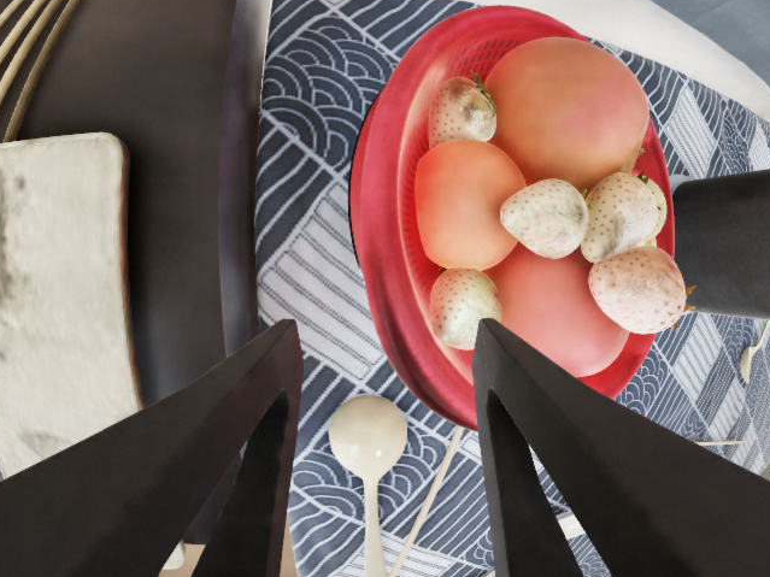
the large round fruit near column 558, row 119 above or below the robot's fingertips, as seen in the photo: above
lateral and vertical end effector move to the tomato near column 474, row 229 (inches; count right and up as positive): +1.1, +0.1
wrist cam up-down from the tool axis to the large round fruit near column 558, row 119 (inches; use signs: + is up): +1.5
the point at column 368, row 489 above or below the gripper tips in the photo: below
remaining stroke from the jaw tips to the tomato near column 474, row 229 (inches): 2.0
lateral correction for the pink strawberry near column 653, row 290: right
